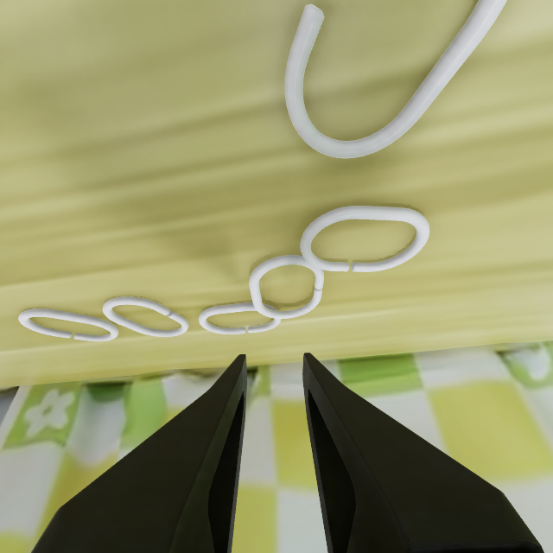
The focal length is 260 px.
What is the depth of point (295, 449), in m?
0.224
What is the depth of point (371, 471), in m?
0.045
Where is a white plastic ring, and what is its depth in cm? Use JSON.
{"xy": [297, 261], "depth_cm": 11.8}
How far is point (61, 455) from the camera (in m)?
0.262
